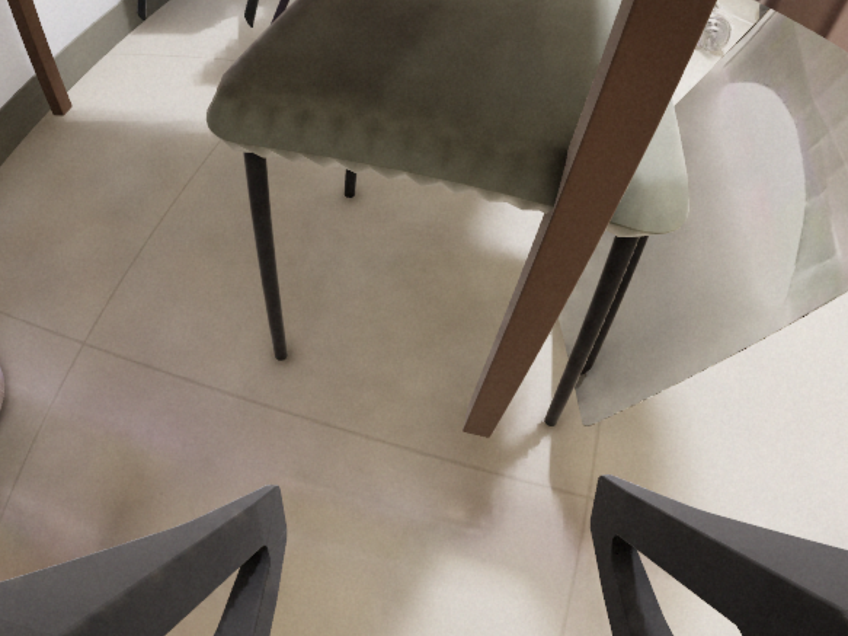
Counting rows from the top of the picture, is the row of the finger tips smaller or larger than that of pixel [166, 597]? Smaller
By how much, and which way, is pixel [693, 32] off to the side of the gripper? 133 mm right
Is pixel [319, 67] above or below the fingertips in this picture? Above
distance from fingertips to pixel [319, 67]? About 379 mm
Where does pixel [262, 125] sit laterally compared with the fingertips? 124 mm left
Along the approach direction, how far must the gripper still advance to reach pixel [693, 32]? About 167 mm
